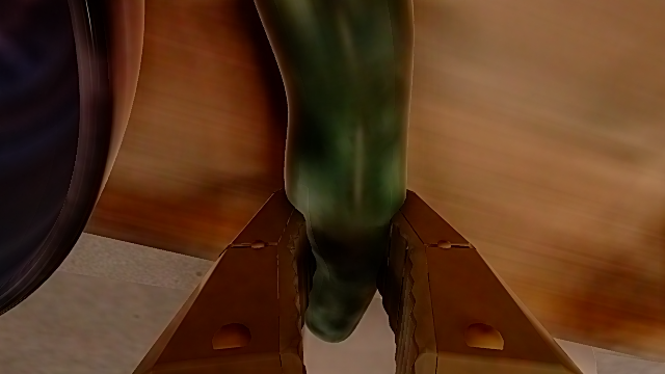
Of the point at (22,276) and the point at (258,216), the one with the larger depth is the point at (258,216).
As for the point at (375,109) and the point at (86,230), the farther away is the point at (86,230).
For the point at (4,236) versus the point at (246,199), the deeper object is the point at (246,199).
From where the picture was taken, the point at (263,1) is about 0.092 meters away.
